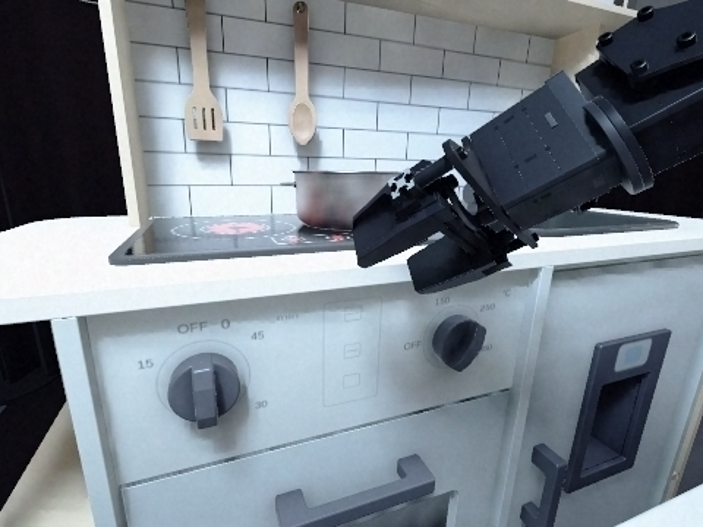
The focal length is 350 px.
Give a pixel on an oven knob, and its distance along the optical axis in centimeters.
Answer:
[450,343], 25.7 centimeters

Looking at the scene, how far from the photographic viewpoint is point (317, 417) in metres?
0.244

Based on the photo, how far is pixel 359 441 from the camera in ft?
0.868

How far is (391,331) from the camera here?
25.0cm

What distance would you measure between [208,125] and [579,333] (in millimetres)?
430

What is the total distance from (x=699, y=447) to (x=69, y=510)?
1203 millimetres

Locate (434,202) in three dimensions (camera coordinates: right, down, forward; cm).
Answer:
(3.1, -2.3, 13.6)

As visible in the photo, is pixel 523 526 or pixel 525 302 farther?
pixel 523 526

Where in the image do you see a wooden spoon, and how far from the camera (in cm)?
(303, 110), 41.5 cm

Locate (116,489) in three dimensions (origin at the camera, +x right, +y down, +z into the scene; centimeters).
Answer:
(-14.0, 13.5, 20.2)

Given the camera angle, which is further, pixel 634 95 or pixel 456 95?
pixel 456 95

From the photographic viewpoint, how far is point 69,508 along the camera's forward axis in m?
0.249

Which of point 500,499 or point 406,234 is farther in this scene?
point 500,499

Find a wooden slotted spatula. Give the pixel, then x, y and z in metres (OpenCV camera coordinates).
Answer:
(198, 35), at (-0.160, -0.237, 0.357)

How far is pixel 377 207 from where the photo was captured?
16.3 centimetres

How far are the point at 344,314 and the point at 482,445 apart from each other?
200mm

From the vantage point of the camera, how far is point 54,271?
188 millimetres

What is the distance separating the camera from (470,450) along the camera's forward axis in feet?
1.037

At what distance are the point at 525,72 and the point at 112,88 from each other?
553 millimetres

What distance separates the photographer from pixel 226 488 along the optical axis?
0.230m
